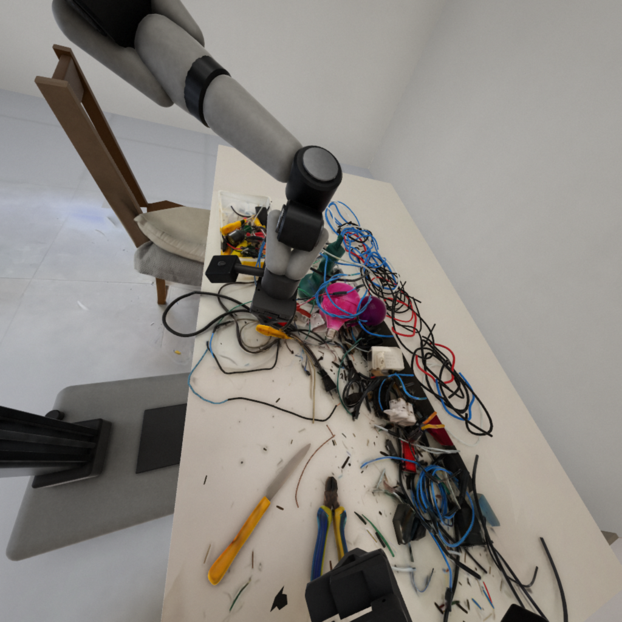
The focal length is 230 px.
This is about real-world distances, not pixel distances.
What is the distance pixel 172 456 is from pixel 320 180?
978 millimetres

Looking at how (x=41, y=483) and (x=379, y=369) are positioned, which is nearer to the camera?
(x=379, y=369)

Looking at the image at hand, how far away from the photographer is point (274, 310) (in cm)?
34.4

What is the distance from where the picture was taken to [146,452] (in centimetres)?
77.5

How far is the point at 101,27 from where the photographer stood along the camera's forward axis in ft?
0.746

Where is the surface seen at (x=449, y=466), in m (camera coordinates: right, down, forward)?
(0.272, 0.304, 0.443)

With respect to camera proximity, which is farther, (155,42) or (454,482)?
(454,482)

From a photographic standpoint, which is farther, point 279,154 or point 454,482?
point 454,482

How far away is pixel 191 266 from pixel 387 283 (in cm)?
76.9

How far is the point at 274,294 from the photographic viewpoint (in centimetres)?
34.6

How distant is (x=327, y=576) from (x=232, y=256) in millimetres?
359

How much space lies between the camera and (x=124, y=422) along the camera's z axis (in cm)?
80.7

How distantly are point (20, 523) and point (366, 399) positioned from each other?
1022 millimetres

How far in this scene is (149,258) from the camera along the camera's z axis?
868 mm

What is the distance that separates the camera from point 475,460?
17.76 inches

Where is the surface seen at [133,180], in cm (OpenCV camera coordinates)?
(-77.9, -57.4, 98.9)

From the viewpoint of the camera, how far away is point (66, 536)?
640mm
